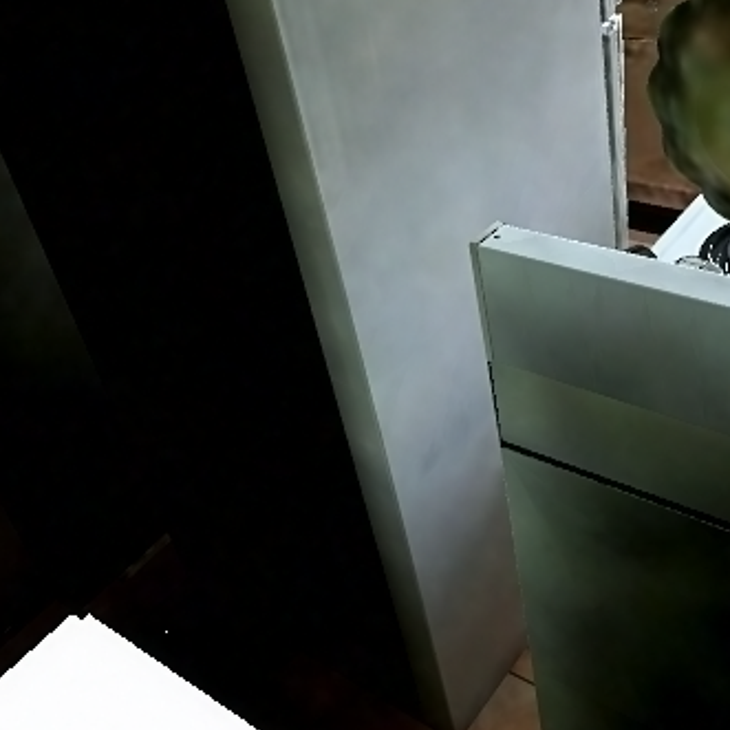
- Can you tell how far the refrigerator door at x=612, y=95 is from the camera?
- Approx. 163 centimetres
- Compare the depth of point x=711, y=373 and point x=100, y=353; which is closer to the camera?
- Point x=711, y=373
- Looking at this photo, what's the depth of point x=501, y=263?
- Approx. 101 centimetres
